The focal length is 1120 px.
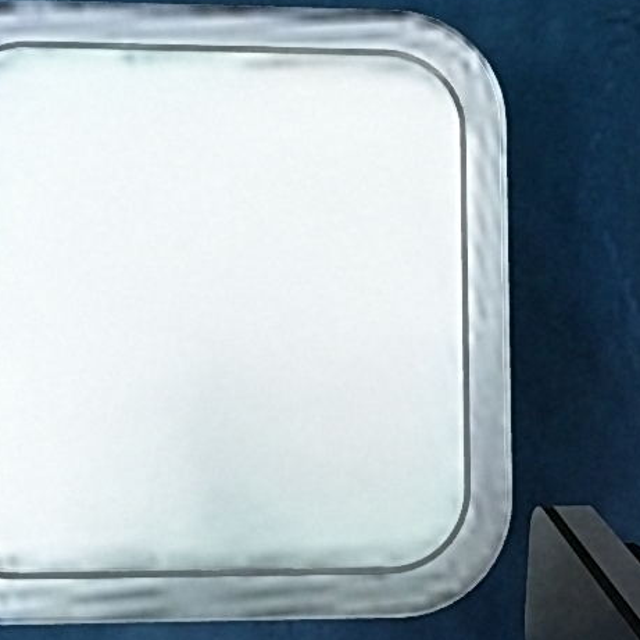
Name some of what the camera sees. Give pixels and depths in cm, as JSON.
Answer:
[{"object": "white bin", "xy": [264, 251], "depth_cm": 25.2}]

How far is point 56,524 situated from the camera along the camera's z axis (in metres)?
0.24

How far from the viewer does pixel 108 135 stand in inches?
9.79

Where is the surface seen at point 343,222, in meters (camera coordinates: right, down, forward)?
(0.005, -0.022, 0.254)

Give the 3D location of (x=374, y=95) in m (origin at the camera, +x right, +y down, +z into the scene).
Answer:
(0.013, -0.052, 0.255)

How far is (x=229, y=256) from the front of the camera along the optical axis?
251 mm

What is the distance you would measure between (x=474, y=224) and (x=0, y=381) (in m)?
0.11

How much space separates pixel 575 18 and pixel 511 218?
85 mm

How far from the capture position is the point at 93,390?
9.72 inches

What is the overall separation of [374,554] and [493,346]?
5.4 centimetres

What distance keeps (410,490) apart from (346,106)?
0.09 m

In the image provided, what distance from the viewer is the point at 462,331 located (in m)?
0.26

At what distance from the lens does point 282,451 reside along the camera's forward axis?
25.1 centimetres

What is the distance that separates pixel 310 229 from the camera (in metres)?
0.25

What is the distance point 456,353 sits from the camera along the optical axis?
25.5 centimetres

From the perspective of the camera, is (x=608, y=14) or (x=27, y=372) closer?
(x=27, y=372)

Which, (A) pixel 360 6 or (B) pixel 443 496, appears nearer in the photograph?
(B) pixel 443 496
